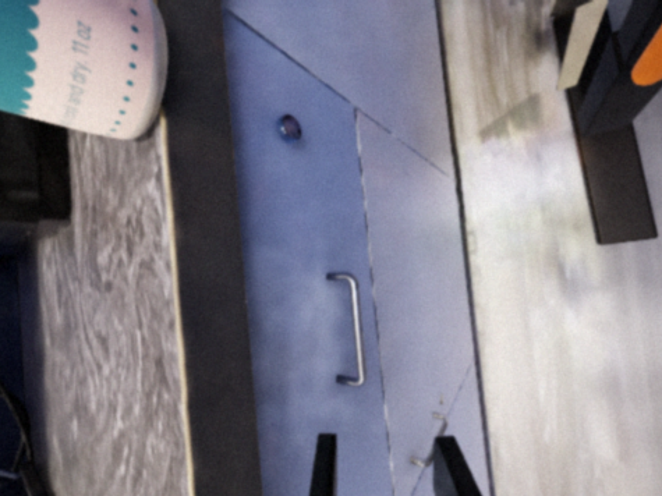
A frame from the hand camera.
The cabinet door at (406, 212): offset from the fingertips, in the hand frame? Roughly is fine.
Right 0.08 metres, up 0.09 metres, forward 0.33 metres
Can you tell which is nearer the fingertips, the black dish rack at (25, 156) or the spot at (138, 106)?
The spot at (138, 106)
Which one's closer to my fingers, the spot at (149, 378) or the spot at (389, 414)?
The spot at (149, 378)
